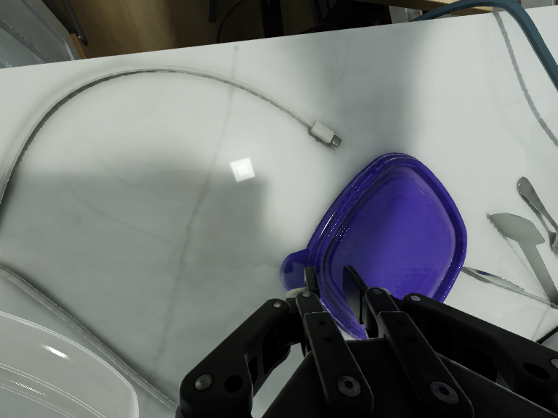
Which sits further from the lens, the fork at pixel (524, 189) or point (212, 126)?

The fork at pixel (524, 189).

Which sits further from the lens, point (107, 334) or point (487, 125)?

Point (487, 125).

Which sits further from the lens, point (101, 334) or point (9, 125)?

Point (101, 334).

